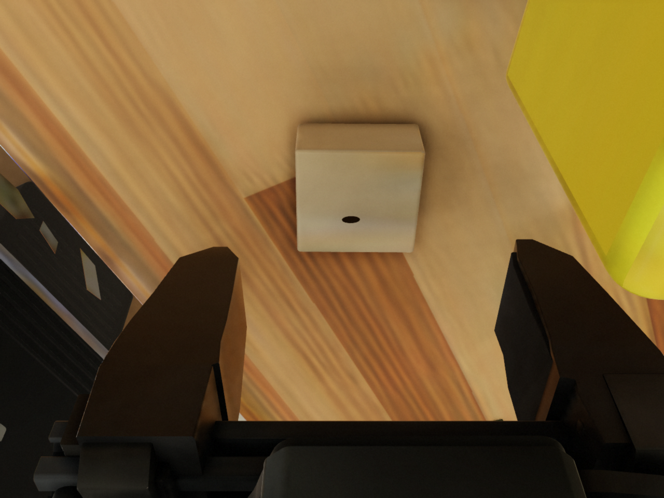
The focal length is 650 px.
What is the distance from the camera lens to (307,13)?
0.142m

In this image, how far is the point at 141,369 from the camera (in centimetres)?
9.4

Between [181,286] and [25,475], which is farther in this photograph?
[25,475]

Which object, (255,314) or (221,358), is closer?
(221,358)

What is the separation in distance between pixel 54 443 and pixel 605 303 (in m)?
0.090

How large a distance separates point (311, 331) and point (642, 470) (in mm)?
128

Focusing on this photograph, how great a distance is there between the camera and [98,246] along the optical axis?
0.181 m

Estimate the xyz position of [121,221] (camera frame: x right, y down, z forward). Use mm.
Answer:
(-57, -7, 176)

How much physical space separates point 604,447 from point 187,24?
0.116m

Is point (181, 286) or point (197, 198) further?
point (197, 198)

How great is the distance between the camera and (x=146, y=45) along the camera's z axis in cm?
14.6

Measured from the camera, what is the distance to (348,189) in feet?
0.506

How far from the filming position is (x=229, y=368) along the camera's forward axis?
107 millimetres

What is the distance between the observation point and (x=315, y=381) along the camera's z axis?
219 mm

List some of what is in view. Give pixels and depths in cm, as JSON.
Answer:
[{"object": "natural wood block", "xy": [351, 166], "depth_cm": 15.0}]

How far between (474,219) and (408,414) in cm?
8.6

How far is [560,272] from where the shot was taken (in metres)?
0.116

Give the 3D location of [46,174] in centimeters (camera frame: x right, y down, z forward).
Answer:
(-7.3, -1.9, 16.6)
